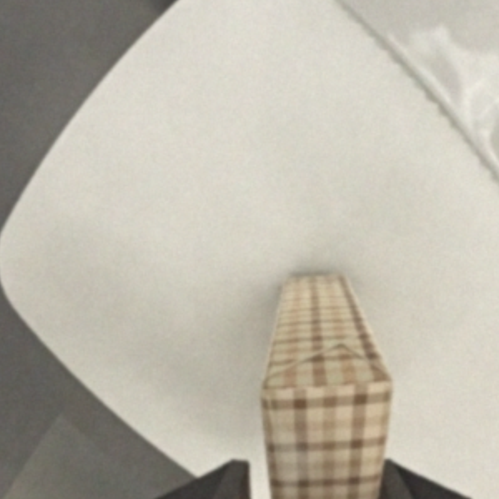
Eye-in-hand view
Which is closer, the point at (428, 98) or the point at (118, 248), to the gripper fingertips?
The point at (118, 248)
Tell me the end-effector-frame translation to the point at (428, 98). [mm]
57 millimetres right, then 163 millimetres up, then 29 millimetres forward
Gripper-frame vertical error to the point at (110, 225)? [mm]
105 millimetres up
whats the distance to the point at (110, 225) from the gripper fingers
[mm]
156 millimetres
